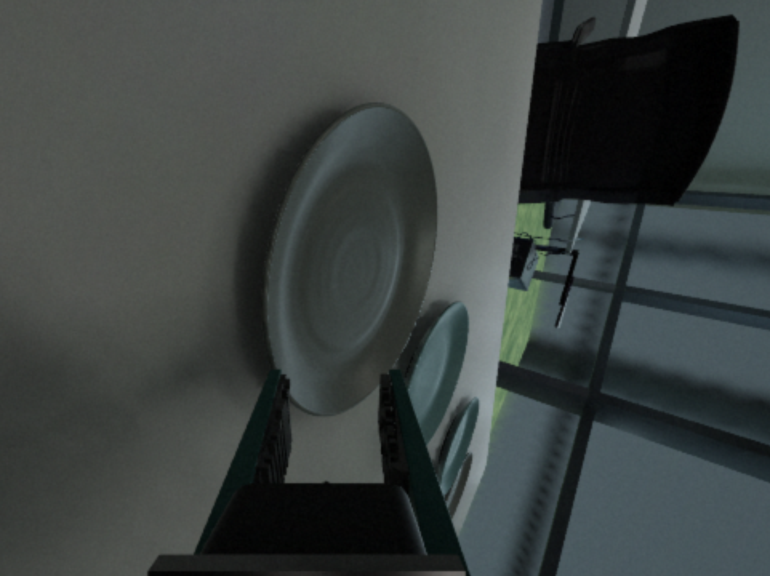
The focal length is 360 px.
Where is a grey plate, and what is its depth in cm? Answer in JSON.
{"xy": [385, 218], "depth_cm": 23.7}
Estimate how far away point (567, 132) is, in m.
1.173
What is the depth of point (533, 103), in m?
1.191
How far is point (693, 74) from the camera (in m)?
0.970
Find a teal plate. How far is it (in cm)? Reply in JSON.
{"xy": [466, 428], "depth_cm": 70.0}
